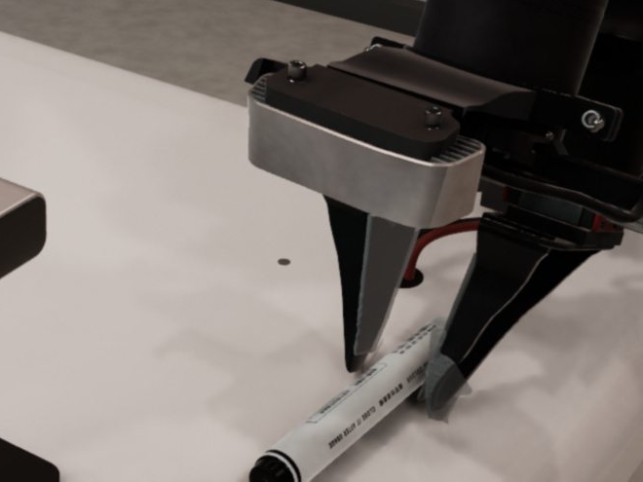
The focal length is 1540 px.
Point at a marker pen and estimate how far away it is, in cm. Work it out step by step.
Pixel: (330, 432)
Edges: (342, 390), (372, 426)
Apparent span = √((372 − 342)² + (426 − 390)²) = 47 px
Actual span ≈ 1.5 cm
Distance = focal length × actual span / apparent span = 1540 × 1.5 / 47 = 49.1 cm
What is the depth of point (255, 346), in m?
0.57
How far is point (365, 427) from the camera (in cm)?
51.1
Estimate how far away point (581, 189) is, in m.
0.50
